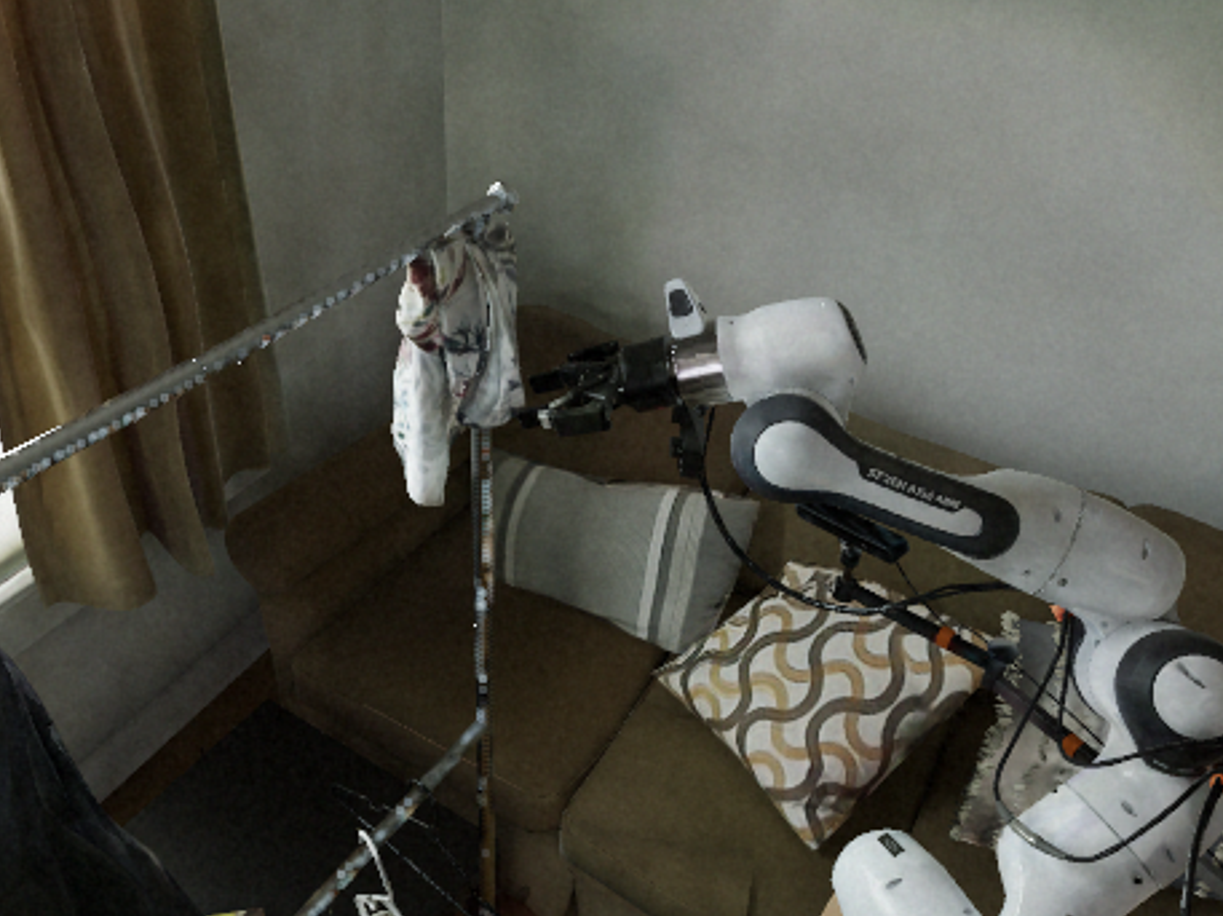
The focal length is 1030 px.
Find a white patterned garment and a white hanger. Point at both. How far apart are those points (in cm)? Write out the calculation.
White patterned garment: pixel (448, 293), depth ≈ 101.7 cm
White hanger: pixel (362, 898), depth ≈ 149.1 cm
Gap in the image plane ≈ 82.3 cm
Depth gap = 149.1 − 101.7 = 47.4 cm
Distance = √(gap in the image plane² + depth gap²) = √(82.3² + 47.4²) = 95.0 cm
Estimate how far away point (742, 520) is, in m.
2.15
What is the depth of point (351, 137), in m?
2.37
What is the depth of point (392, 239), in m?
2.63
